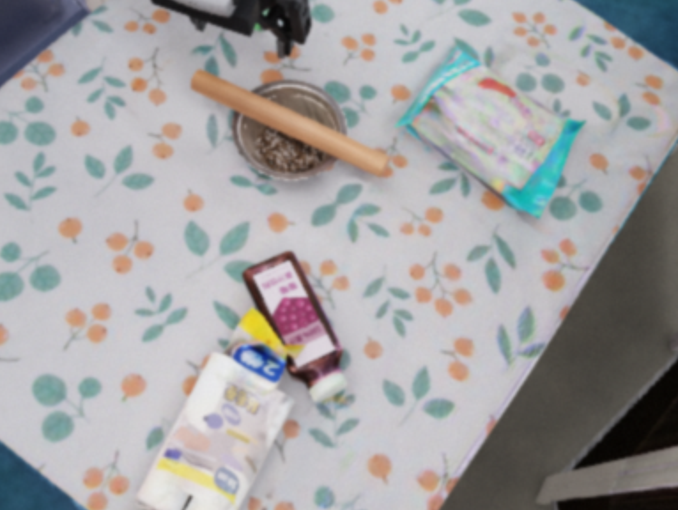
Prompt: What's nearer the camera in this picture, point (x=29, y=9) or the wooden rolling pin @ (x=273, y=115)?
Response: the wooden rolling pin @ (x=273, y=115)

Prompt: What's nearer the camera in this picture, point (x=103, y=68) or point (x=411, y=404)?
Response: point (x=411, y=404)

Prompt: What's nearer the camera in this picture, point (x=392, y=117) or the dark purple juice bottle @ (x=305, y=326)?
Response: the dark purple juice bottle @ (x=305, y=326)

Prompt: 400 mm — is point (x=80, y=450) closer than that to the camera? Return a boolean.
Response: false

